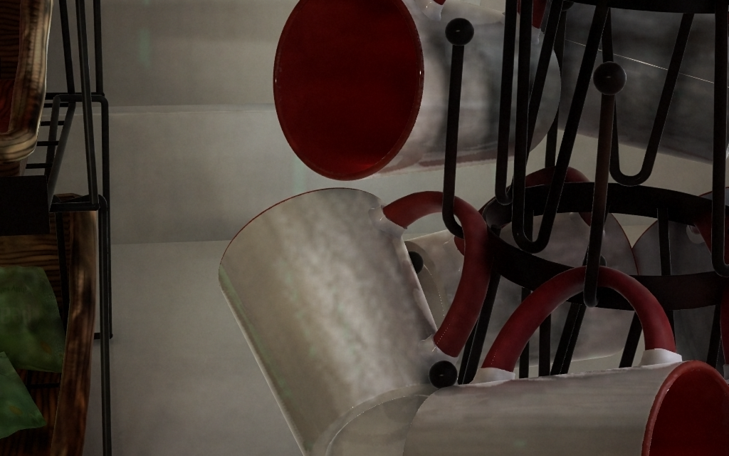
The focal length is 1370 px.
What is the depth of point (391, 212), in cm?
61.7
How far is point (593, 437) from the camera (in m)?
0.481
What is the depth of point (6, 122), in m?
0.792
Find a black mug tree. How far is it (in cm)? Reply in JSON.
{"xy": [535, 197], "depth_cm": 65.8}
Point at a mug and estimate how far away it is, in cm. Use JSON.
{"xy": [335, 271], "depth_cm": 59.3}
